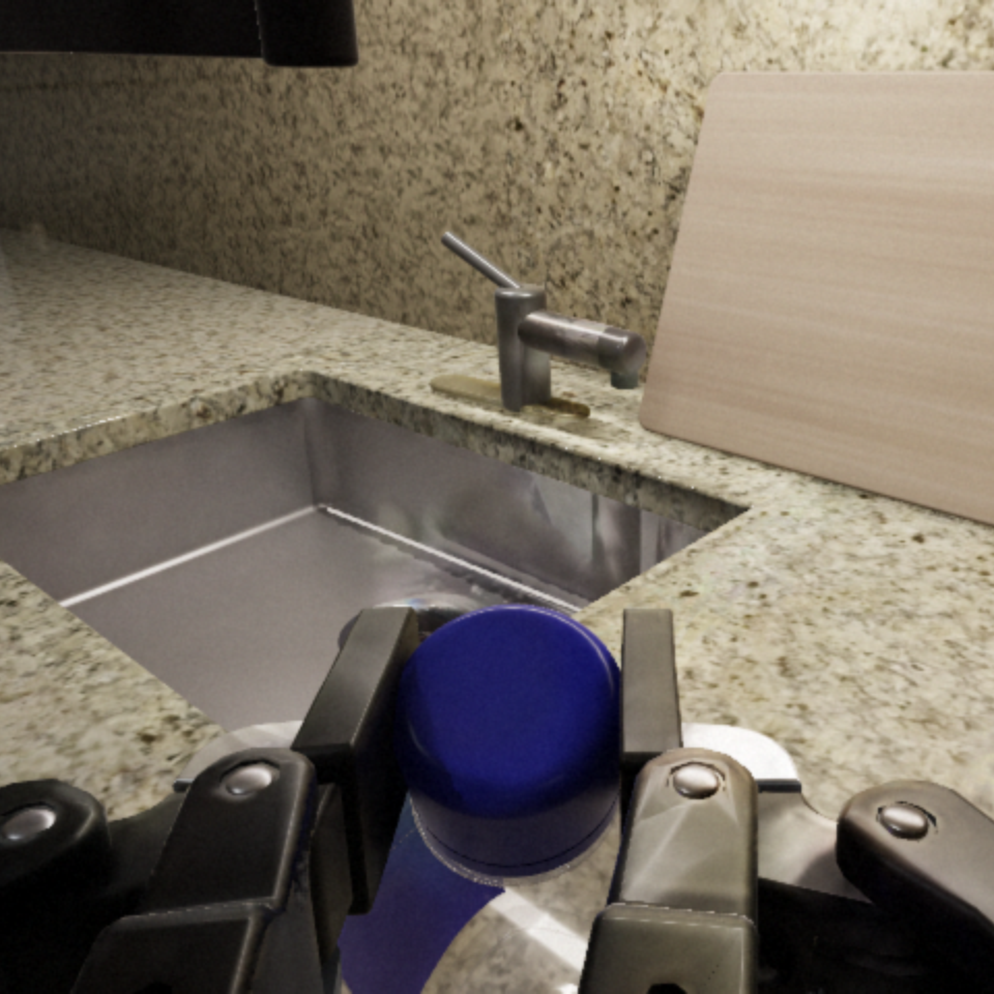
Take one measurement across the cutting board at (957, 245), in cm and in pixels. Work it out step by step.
Physical span ≈ 31.0 cm
Edge pixels: (957, 70), (957, 517)
Span in pixels = 517 - 70 = 447 px
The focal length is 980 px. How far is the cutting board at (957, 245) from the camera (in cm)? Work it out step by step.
Depth = focal length * physical span / span in pixels = 980 * 31.0 / 447 = 68.0 cm
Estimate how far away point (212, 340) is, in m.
1.143
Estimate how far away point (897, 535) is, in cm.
66.1
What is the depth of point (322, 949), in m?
0.097
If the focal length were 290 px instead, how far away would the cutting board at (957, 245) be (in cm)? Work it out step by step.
Depth = focal length * physical span / span in pixels = 290 * 31.0 / 447 = 20.1 cm
